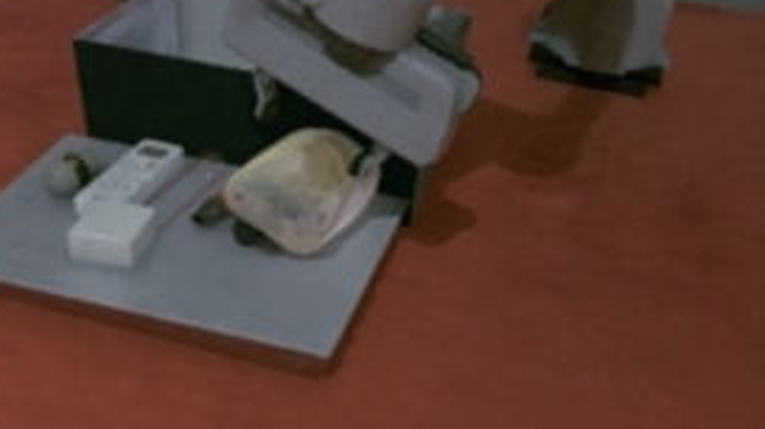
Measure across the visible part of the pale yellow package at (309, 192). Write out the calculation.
Physical size ~ 9.1 cm
Opposite edges: (266, 148), (344, 227)
Apparent size = sqrt((344 - 266)**2 + (227 - 148)**2) = 111 px
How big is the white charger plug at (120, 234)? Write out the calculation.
Physical size ~ 6.5 cm
Opposite edges: (70, 228), (150, 238)
Apparent size = sqrt((150 - 70)**2 + (238 - 228)**2) = 81 px
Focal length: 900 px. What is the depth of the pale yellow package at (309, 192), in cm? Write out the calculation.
Depth = focal length * physical size / apparent size = 900 * 9.1 / 111 = 73.8 cm
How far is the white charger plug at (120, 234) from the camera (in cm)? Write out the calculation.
Depth = focal length * physical size / apparent size = 900 * 6.5 / 81 = 72.2 cm
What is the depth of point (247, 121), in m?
0.852
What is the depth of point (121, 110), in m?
0.888
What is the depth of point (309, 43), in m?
0.687
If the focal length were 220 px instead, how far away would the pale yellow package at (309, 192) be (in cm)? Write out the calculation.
Depth = focal length * physical size / apparent size = 220 * 9.1 / 111 = 18.0 cm
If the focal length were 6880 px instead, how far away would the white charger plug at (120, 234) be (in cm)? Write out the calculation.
Depth = focal length * physical size / apparent size = 6880 * 6.5 / 81 = 552.1 cm
